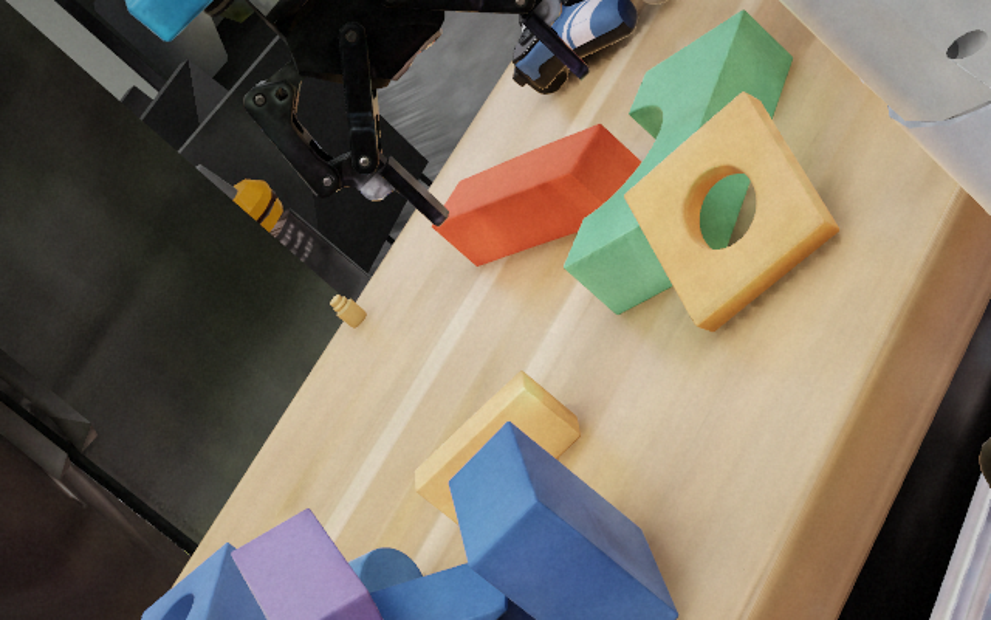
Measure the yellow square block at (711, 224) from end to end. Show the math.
Physical size ≈ 7.7 cm
Edge pixels: (661, 266), (795, 157)
Size in the image = √((795 − 661)² + (266 − 157)²) = 173 px
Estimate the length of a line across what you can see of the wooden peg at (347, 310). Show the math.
Physical size ≈ 2.4 cm
Edge pixels: (333, 298), (361, 322)
Size in the image = √((361 − 333)² + (322 − 298)²) = 37 px
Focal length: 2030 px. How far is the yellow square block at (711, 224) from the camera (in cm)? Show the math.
Distance = focal length × physical size ÷ size in the image = 2030 × 7.7 ÷ 173 = 90.4 cm
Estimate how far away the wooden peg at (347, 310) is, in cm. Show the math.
Distance = focal length × physical size ÷ size in the image = 2030 × 2.4 ÷ 37 = 131.7 cm
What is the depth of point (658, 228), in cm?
91.3
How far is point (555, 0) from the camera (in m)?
0.897
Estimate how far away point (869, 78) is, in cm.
60.4
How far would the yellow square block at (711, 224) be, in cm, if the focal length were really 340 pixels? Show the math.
Distance = focal length × physical size ÷ size in the image = 340 × 7.7 ÷ 173 = 15.1 cm
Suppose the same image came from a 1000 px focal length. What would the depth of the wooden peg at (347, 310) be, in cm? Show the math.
Distance = focal length × physical size ÷ size in the image = 1000 × 2.4 ÷ 37 = 64.9 cm
